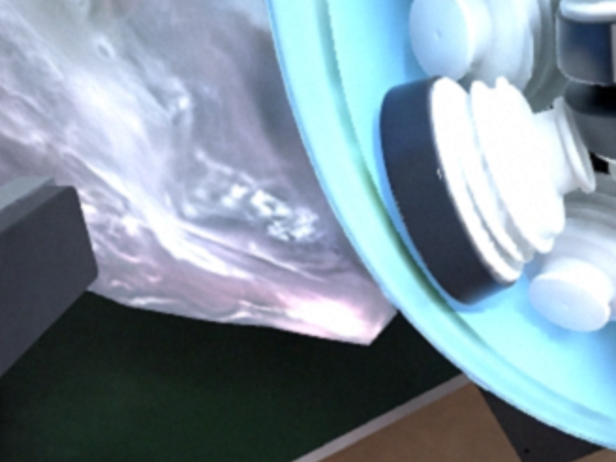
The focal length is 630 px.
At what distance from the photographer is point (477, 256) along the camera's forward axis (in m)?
0.181

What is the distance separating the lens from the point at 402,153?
7.19 inches

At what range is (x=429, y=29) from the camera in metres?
0.217

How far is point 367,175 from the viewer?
18.3cm

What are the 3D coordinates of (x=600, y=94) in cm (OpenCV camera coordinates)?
(8.3, -3.9, 17.0)

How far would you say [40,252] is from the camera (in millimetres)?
76

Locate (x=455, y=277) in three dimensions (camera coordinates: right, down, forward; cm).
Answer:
(4.6, 1.4, 18.6)

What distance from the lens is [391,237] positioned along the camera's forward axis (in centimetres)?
19.2

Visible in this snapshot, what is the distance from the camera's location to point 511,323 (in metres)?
0.233

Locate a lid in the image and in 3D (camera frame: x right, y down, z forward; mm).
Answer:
(457, 207), at (44, -7, 177)

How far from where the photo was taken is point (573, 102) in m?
0.176

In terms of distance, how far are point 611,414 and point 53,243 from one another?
0.213m
